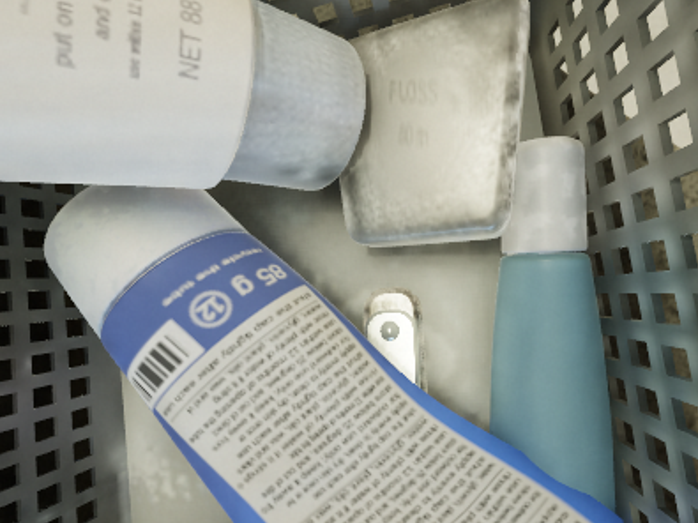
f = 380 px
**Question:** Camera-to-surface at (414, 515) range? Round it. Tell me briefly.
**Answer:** The camera is 8 cm from the surface at (414, 515).

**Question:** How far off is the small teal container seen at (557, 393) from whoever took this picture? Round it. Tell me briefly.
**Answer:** Approximately 7 cm.

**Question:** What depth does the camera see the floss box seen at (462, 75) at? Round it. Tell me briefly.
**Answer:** Estimated at 8 cm.

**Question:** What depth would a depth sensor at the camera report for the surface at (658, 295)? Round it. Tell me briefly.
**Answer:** Roughly 6 cm.

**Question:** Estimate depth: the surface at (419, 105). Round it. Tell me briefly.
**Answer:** Maybe 8 cm.

